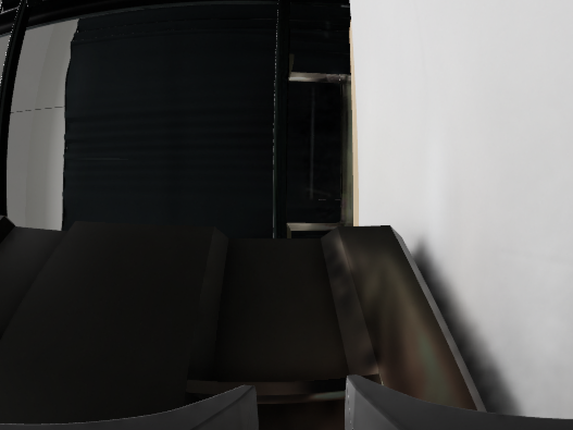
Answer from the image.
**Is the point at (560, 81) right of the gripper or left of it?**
Right

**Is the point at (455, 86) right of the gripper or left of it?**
Right

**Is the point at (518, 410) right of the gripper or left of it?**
Right

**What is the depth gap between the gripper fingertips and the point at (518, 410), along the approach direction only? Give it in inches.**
0.8 in

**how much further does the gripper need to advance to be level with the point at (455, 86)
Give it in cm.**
7.1 cm

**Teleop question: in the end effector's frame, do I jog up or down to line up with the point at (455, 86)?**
Up

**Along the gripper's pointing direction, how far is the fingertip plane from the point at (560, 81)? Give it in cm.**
0.7 cm

